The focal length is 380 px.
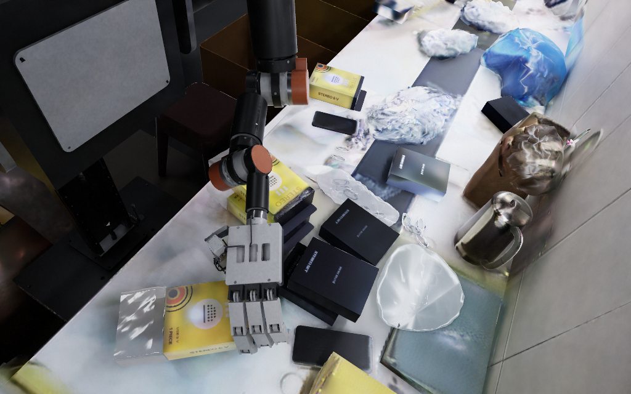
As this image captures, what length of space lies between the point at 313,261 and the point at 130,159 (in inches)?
59.16

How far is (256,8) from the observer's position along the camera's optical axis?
0.825 metres

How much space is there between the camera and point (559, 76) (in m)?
1.503

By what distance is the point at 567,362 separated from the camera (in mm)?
604

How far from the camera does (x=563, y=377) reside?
0.595m

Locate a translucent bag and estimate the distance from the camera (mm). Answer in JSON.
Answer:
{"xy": [429, 304], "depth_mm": 843}

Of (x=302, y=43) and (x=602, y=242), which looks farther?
(x=302, y=43)

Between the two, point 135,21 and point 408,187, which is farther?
point 408,187

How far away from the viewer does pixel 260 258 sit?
2.307 feet

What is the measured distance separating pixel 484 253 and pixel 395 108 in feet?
1.920

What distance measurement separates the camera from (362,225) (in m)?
1.000

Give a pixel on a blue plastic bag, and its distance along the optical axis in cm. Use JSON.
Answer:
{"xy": [531, 55], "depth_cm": 147.8}

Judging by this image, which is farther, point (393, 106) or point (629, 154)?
point (393, 106)

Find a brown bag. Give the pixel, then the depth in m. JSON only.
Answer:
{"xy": [529, 159], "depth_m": 1.015}

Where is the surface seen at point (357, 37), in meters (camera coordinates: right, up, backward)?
(0.177, 0.677, -1.626)

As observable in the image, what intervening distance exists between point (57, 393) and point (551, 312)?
95.5cm

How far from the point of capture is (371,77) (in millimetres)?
1474

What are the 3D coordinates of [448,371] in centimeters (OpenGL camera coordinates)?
(28.7, -37.7, -82.6)

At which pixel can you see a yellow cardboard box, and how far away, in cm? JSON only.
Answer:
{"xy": [204, 304], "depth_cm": 77.3}

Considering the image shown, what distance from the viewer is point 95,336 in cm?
80.0

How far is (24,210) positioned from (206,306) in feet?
4.783
